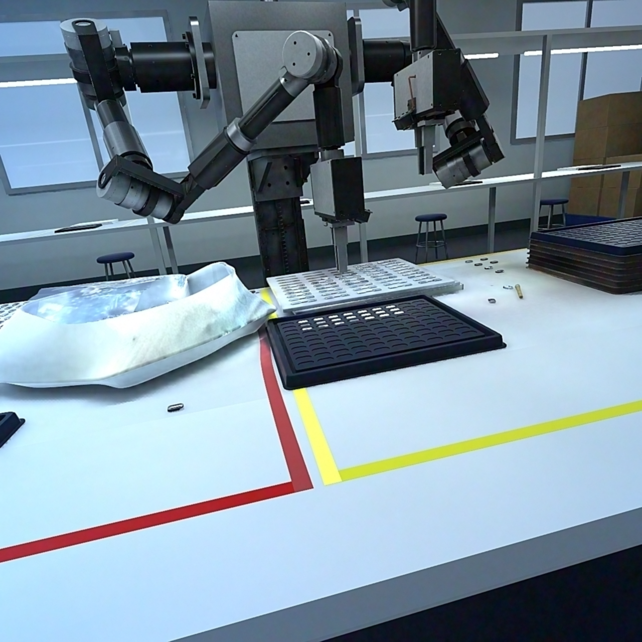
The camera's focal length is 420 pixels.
<question>Camera distance of the dark trays at (544, 262), in meters? Just the number.</question>
<answer>0.738</answer>
<question>If you measured from the camera, how much farther would point (389, 277) be than the dark slotted tray at (437, 332), in meters? Just the number.</question>
<answer>0.229</answer>
<question>What's the range from the camera to the flat rectangular slab at (294, 296), in meters? Just the number.</question>
<answer>0.681</answer>
<question>How far is point (530, 390) from where the picture was taken, in meters? Just the number.</question>
<answer>0.385</answer>
<question>Now determine: point (130, 607) or the empty dark tray at (616, 237), which is farther from the camera?</question>
<answer>empty dark tray at (616, 237)</answer>
<question>Depth to point (242, 570), please. I need it in meters. Just the number.</question>
<answer>0.237</answer>
